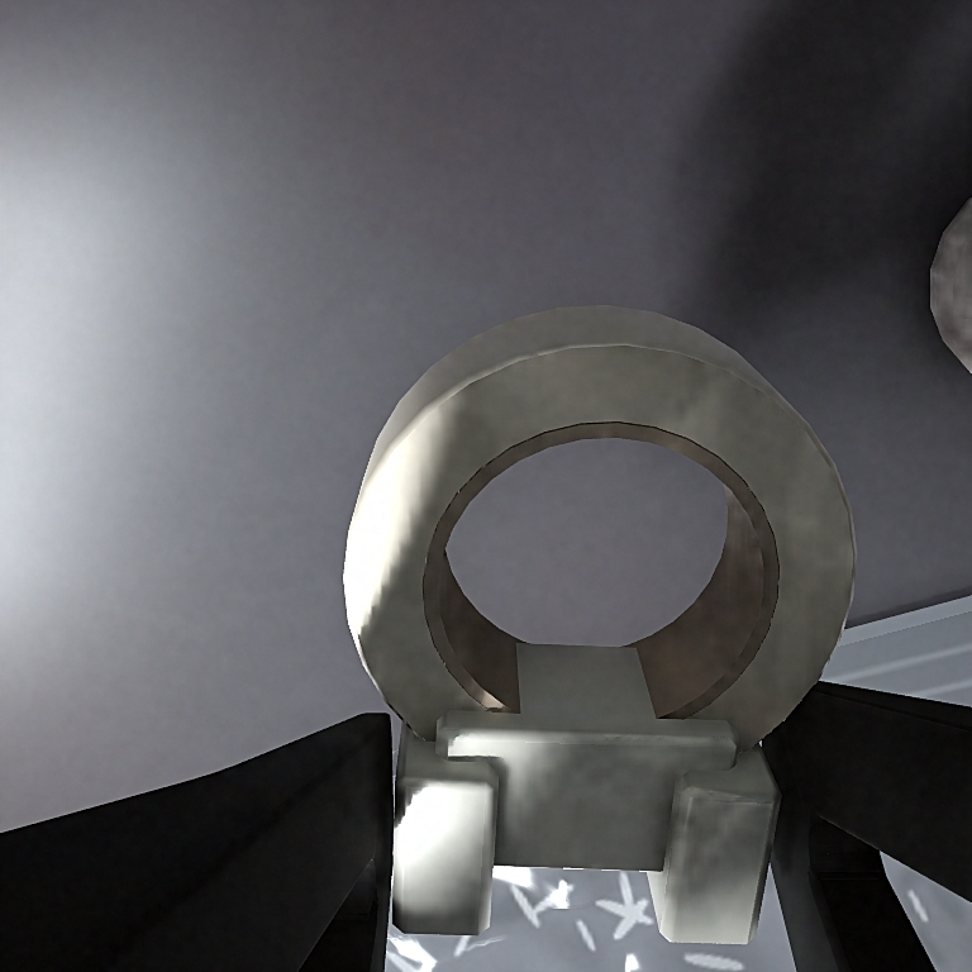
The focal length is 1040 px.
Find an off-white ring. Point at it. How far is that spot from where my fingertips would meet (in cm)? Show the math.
Where the fingertips would meet: at (577, 760), depth ≈ 9.7 cm
Off-white ring: at (500, 742), depth ≈ 8.0 cm
Ahead = object depth − fingertip depth = 8.0 − 9.7 = -1.7 cm
Right of the fingertips ≈ -0.7 cm
Down from the fingertips ≈ -0.6 cm
Straight-line distance = √(ahead² + right² + down²) = √((-1.7)² + (-0.7)² + (-0.6)²) = 1.9 cm
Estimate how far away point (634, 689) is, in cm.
8.7
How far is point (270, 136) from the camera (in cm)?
13.5
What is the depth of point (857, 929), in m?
0.079
